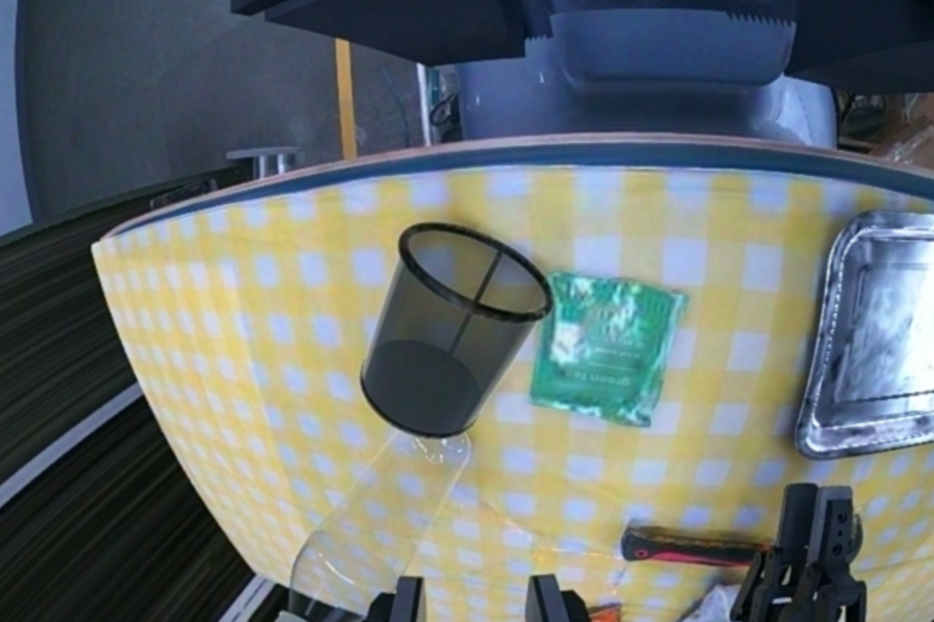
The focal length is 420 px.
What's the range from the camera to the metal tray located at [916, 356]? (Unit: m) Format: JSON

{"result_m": 0.174}

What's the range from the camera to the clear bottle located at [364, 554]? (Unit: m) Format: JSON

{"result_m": 0.193}

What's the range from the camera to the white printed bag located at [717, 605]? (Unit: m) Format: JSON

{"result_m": 0.302}

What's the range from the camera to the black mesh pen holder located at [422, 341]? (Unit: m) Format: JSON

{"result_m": 0.198}

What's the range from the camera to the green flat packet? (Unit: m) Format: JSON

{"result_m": 0.256}

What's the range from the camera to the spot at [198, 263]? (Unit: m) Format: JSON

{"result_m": 0.352}

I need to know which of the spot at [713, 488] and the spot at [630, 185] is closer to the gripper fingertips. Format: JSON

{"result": "spot at [630, 185]"}

